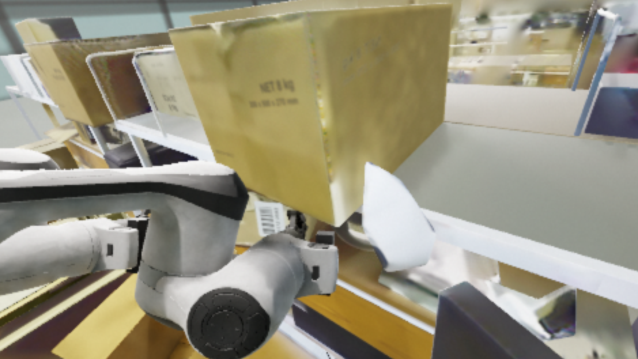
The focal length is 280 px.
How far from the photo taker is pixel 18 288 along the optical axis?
391mm

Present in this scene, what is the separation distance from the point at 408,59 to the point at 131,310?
968mm

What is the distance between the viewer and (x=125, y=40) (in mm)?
1014

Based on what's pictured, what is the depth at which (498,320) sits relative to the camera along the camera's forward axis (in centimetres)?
25.5

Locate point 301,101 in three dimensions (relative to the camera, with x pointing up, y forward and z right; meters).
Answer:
(0.093, 0.333, -0.021)

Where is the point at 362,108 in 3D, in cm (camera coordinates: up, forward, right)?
(10.0, 39.1, 6.1)

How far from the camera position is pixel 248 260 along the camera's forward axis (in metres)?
0.30

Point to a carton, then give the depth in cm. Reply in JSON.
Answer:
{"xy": [65, 76], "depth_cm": 92.7}

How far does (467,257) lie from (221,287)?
0.49 m

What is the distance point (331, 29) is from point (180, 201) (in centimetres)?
23.9

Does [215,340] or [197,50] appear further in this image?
[197,50]

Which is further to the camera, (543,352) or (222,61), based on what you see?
(222,61)

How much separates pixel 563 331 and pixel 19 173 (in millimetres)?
655

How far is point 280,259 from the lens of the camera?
0.33 meters

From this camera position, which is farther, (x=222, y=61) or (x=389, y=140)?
(x=389, y=140)

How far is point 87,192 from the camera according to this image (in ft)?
0.77

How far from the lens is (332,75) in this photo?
0.32 metres

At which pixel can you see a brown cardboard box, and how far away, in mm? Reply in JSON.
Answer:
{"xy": [331, 102], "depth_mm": 332}

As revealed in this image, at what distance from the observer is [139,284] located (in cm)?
30.4
